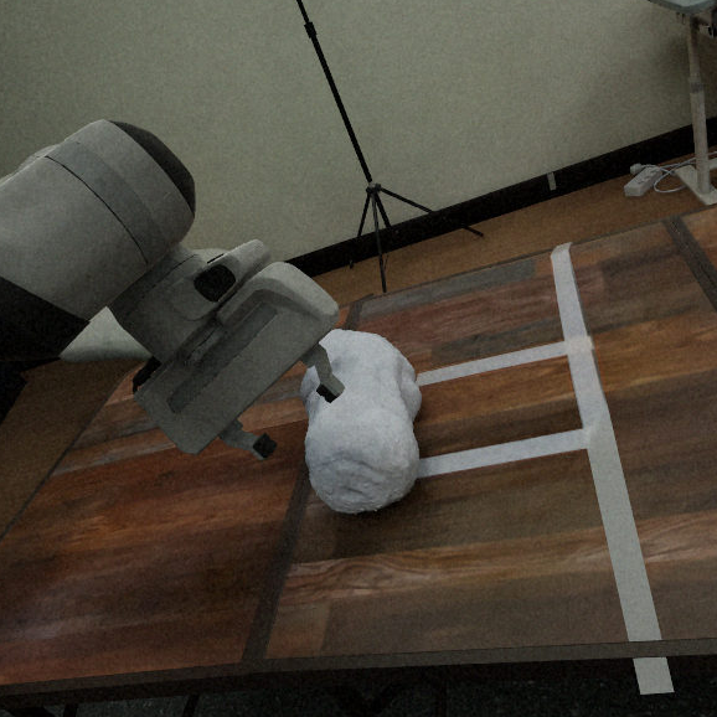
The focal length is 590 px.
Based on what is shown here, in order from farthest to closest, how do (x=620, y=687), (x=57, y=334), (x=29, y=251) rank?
(x=620, y=687) → (x=57, y=334) → (x=29, y=251)

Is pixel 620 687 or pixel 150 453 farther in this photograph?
pixel 620 687

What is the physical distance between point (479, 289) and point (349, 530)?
417 millimetres

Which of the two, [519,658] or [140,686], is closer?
[519,658]

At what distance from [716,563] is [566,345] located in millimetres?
300

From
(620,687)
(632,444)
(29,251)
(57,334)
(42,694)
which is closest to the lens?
(29,251)

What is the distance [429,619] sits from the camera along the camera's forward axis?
452 mm

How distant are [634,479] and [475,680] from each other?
8.01 inches

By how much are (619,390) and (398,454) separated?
229 mm

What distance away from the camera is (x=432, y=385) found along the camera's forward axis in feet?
2.279

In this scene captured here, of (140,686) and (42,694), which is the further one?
(42,694)

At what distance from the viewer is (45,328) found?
0.368 meters

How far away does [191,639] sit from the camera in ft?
1.733

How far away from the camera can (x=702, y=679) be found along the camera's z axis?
3.150 ft

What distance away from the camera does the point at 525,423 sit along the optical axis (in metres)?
0.583

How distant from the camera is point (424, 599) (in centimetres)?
46.8

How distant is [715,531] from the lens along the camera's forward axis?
420mm

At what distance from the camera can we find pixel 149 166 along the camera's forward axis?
389 millimetres

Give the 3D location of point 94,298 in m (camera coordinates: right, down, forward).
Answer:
(-0.171, -0.039, 0.391)

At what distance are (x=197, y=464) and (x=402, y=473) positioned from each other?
1.091ft

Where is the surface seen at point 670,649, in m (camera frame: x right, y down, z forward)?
(0.198, 0.184, 0.369)

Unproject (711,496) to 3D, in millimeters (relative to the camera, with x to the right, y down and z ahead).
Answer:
(268, 105, 442)

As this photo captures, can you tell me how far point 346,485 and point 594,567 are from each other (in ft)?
0.703
